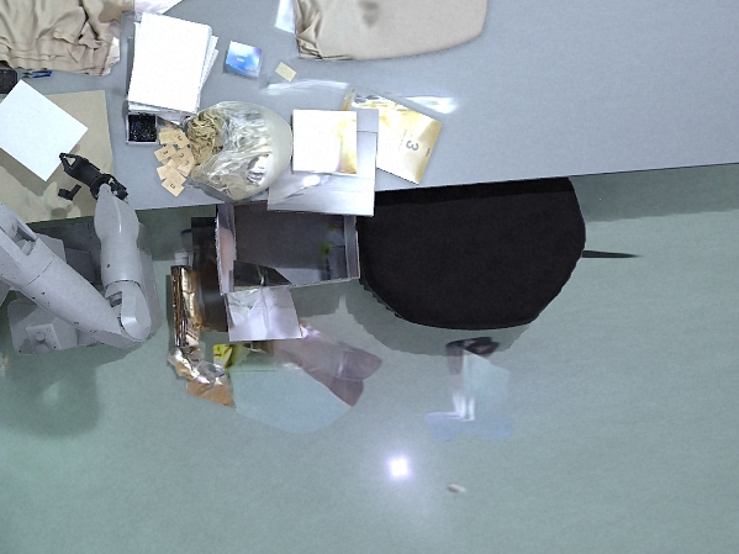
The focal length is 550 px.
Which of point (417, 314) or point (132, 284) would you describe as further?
point (417, 314)

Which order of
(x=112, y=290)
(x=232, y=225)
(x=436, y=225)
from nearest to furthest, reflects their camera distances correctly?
(x=112, y=290) → (x=436, y=225) → (x=232, y=225)

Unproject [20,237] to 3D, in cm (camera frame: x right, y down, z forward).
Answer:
(-82.6, -9.4, 129.8)

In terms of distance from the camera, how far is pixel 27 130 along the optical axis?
5.610ft

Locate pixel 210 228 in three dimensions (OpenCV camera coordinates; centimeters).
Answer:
(-70.0, -21.2, 241.5)

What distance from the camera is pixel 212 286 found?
2.400 m

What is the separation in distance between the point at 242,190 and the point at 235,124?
8.44 inches

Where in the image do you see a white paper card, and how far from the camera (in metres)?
(40, 130), 1.708 metres

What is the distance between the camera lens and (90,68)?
6.064ft

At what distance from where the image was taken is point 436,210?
216.7 centimetres

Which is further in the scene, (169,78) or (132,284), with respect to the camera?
(169,78)

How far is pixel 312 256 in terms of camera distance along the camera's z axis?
102.36 inches

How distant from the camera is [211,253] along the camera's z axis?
7.965ft

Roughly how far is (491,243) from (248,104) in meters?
1.051

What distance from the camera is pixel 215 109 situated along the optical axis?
180.2 centimetres

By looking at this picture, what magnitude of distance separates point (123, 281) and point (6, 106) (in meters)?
0.748

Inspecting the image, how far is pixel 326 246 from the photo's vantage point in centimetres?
260.9

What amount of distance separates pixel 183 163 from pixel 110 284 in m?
0.548
